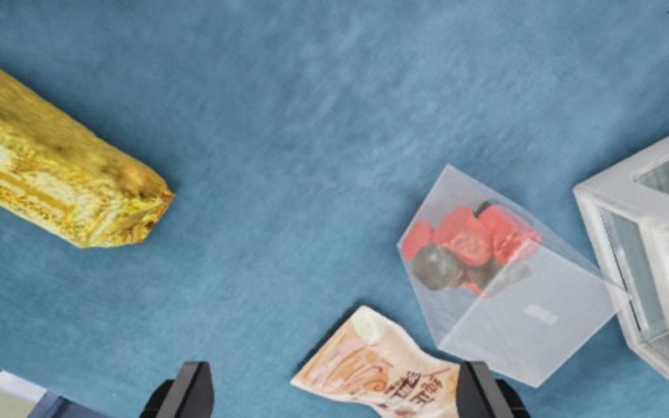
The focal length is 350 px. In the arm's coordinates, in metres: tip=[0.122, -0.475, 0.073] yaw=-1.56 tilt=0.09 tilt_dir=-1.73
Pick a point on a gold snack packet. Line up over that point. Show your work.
Gold snack packet: pixel (77, 207)
Where the gripper would land: (315, 201)
Gap right in the picture ≈ -0.147 m
Gap up in the picture ≈ 0.021 m
Picture right, in the arm's axes = (cos(yaw), sin(yaw)) = (cos(-1.56), sin(-1.56)) = (0.011, -1.000)
Picture up, in the arm's axes = (-sin(yaw), cos(yaw)) = (1.000, 0.011)
Move = gap right · picture right + gap up · picture up = -0.147 · (0.011, -1.000) + 0.021 · (1.000, 0.011) = (0.019, 0.147) m
New position = tip + move = (0.122, -0.475) + (0.019, 0.147) = (0.141, -0.328) m
Length of the move = √(0.019² + 0.147²) = 0.148 m
Lined up already (within 0.02 m)? 0.148 ≥ 0.02, so no
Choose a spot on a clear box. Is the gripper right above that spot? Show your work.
Clear box: pixel (540, 314)
Where the gripper would land: (315, 201)
Gap right in the picture ≈ 0.120 m
Gap up in the picture ≈ -0.028 m
Picture right, in the arm's axes = (cos(yaw), sin(yaw)) = (cos(-1.56), sin(-1.56)) = (0.011, -1.000)
Picture up, in the arm's axes = (-sin(yaw), cos(yaw)) = (1.000, 0.011)
Move = gap right · picture right + gap up · picture up = 0.120 · (0.011, -1.000) + (-0.028) · (1.000, 0.011) = (-0.027, -0.120) m
New position = tip + move = (0.122, -0.475) + (-0.027, -0.120) = (0.095, -0.595) m
Length of the move = √((-0.027)² + (-0.120)²) = 0.123 m
Lined up (within 0.02 m)? 0.123 ≥ 0.02, so no
